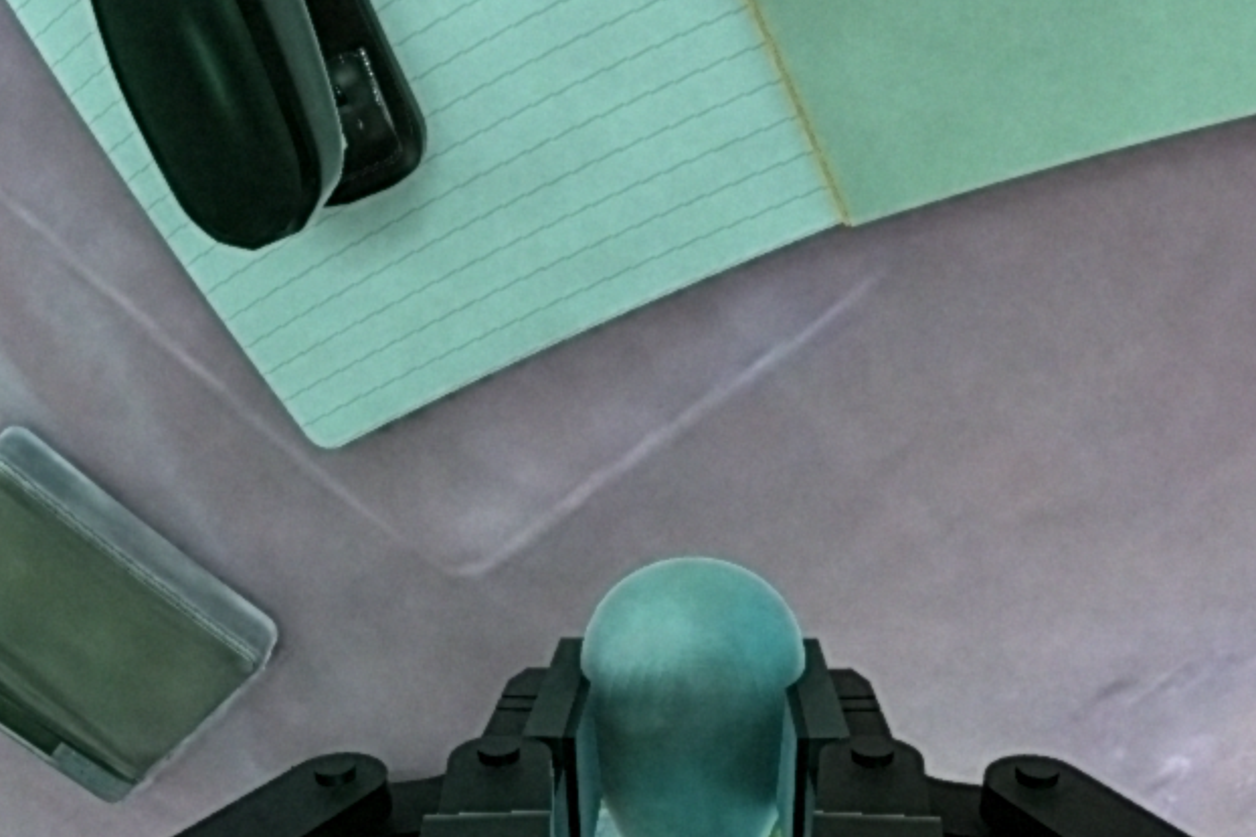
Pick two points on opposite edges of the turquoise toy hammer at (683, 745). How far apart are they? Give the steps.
True span ~ 2.7 cm
Endpoints: (598, 759), (782, 729)
Span in the image = sqrt((782 - 598)**2 + (759 - 729)**2) = 186 px
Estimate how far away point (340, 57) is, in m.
0.17
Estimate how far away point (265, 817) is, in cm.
9.9
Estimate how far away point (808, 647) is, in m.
0.15
